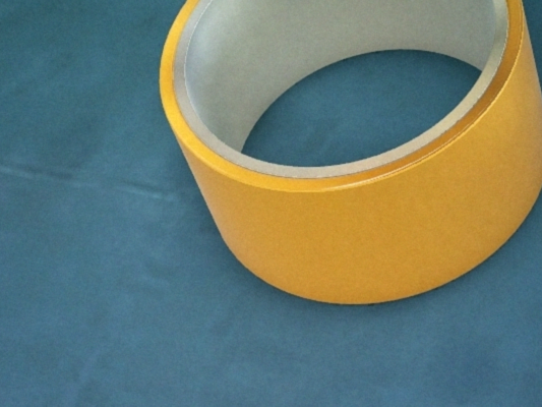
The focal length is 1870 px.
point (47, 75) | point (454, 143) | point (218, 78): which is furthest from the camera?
point (47, 75)

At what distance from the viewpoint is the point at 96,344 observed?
0.467 m

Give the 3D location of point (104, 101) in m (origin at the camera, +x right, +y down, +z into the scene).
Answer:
(-0.046, -0.028, 0.517)

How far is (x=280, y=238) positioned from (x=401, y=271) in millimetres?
30

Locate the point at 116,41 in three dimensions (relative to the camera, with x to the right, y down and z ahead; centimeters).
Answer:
(-4.4, -4.6, 53.0)

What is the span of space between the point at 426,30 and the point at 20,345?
5.24 inches

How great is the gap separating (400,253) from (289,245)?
26 mm

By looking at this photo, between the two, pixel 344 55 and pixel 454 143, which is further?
pixel 344 55

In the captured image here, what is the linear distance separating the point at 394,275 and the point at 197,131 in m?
0.058

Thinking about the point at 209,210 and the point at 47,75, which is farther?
the point at 47,75

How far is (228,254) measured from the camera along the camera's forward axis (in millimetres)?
474

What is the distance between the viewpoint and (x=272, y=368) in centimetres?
44.9

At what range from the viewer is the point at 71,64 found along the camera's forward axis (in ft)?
1.736

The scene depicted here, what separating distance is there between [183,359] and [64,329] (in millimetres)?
35

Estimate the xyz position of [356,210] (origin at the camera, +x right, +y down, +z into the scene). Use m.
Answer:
(0.019, 0.002, 0.423)

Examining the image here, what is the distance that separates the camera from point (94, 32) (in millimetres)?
535

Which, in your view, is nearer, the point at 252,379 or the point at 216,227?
the point at 252,379

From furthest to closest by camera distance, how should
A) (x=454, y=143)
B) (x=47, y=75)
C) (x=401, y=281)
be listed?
(x=47, y=75) > (x=401, y=281) > (x=454, y=143)

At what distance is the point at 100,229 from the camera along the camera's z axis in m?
0.490

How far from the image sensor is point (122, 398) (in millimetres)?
455

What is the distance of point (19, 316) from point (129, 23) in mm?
100

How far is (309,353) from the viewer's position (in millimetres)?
449

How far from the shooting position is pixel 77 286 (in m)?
0.480
